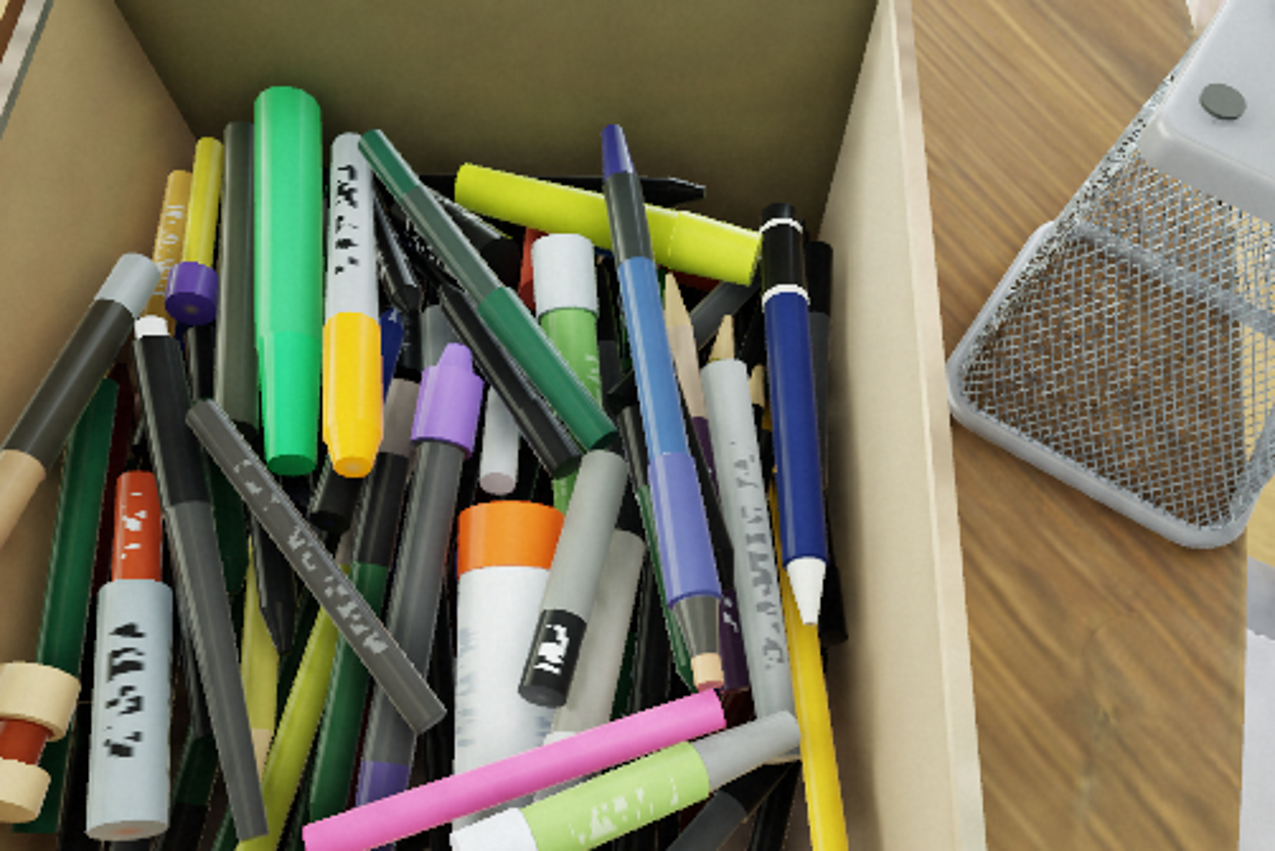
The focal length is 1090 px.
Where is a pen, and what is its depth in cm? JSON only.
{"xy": [212, 618], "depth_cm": 23.2}
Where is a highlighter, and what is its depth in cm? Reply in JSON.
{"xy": [278, 270], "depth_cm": 26.3}
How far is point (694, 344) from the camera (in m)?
0.276
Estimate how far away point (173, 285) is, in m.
0.262
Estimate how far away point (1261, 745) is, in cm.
70.4
